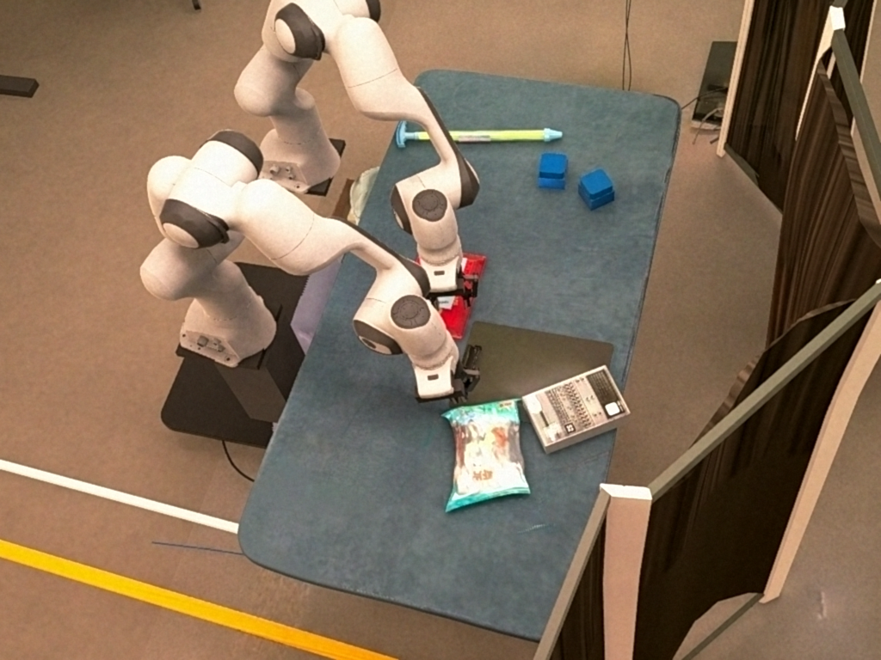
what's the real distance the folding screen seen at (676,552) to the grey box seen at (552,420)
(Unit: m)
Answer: Approx. 0.53 metres.
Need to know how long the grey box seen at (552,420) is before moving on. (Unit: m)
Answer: Approx. 0.19 metres.
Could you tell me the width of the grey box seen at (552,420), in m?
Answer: Approx. 0.13 metres.
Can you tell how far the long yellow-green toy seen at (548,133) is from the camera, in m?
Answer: Approx. 2.43 metres.
